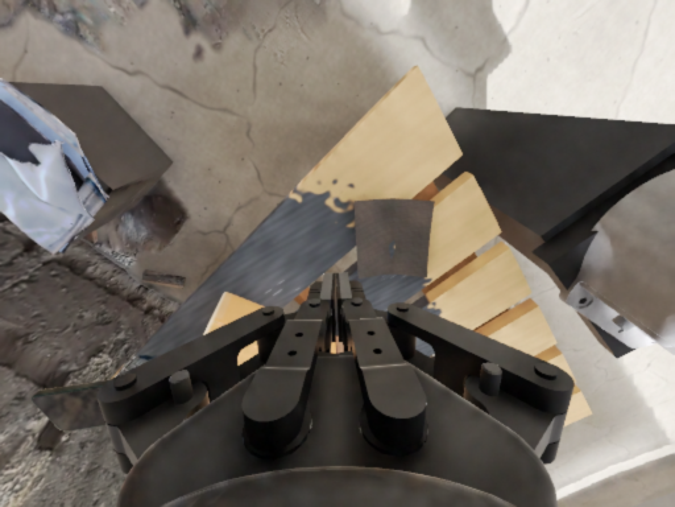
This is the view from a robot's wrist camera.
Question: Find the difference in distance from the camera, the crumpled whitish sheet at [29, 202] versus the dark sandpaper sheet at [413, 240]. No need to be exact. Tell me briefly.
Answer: Looks like 0.13 m.

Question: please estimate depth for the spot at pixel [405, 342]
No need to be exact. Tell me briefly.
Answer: 0.11 m from the camera.

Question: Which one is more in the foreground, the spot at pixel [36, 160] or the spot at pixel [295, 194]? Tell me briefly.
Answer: The spot at pixel [295, 194] is closer to the camera.

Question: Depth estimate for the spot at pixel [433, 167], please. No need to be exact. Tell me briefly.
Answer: Looks like 0.26 m.

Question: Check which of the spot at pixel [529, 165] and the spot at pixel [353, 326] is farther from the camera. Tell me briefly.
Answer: The spot at pixel [529, 165].

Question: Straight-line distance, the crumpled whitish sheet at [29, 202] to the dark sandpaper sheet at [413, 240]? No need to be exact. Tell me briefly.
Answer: It comes to 0.58 m.

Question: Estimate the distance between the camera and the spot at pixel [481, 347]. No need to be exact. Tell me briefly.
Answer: The depth is 0.08 m.

